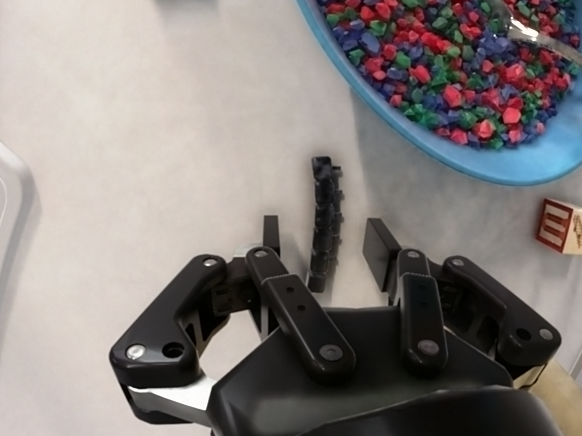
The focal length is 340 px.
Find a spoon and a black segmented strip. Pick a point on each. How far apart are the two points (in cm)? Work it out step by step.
Spoon: at (577, 58), depth ≈ 8.9 cm
Black segmented strip: at (324, 223), depth ≈ 17.0 cm
Offset across the image ≈ 13.4 cm
Depth offset = 17.0 - 8.9 = 8.1 cm
Distance = √(offset across the image² + depth offset²) = √(13.4² + 8.1²) = 15.7 cm
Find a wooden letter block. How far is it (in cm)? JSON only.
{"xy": [571, 225], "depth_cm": 14.8}
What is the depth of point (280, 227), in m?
0.181
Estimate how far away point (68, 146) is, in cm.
16.4
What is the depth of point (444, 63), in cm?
11.4
